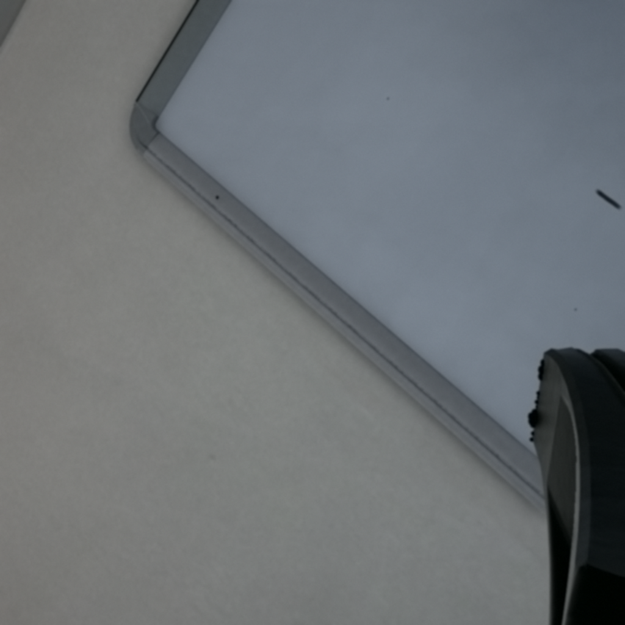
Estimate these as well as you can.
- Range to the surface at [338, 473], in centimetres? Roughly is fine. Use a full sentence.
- From where the picture was taken, the surface at [338, 473] is about 34 centimetres away.
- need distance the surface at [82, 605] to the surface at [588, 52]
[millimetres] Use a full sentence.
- The estimated distance from the surface at [588, 52] to the surface at [82, 605] is 391 millimetres.
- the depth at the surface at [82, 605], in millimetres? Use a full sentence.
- From the lens, the surface at [82, 605] is about 400 millimetres away.
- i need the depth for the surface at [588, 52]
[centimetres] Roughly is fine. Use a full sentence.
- In this image, the depth of the surface at [588, 52] is roughly 28 centimetres.
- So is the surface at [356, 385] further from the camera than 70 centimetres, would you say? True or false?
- False
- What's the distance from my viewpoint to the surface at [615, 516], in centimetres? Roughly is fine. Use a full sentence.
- From the viewpoint of this photo, the surface at [615, 516] is 7 centimetres away.
